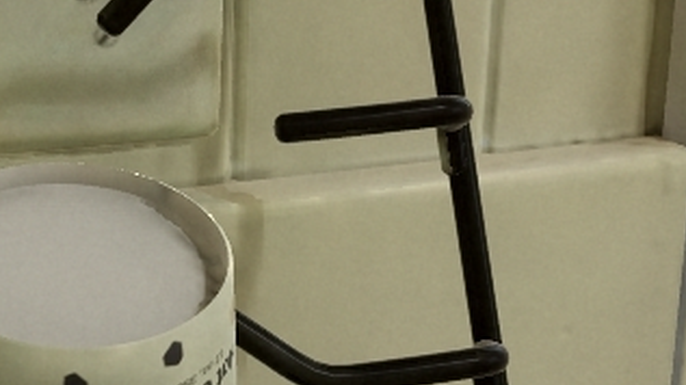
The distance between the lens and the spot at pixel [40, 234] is 13.8 inches.
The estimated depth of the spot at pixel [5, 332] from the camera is 12.8 inches.
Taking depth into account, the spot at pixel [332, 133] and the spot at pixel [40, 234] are 3.5 inches apart.
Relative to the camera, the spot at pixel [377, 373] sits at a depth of 16.2 inches.
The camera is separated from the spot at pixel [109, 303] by 13.2 inches.
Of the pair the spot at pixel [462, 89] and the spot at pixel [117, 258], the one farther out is the spot at pixel [462, 89].
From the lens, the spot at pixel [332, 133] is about 16.3 inches away.
